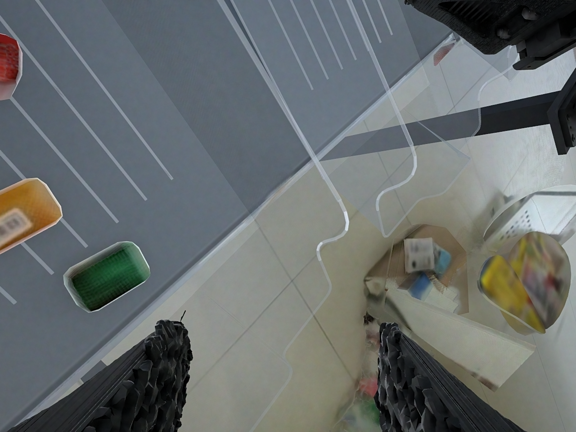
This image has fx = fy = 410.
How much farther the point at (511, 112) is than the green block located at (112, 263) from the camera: 57.2 centimetres.
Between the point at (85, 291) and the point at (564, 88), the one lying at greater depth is the point at (564, 88).
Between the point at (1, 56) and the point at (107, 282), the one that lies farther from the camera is the point at (107, 282).
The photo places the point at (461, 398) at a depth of 6.2 centimetres.
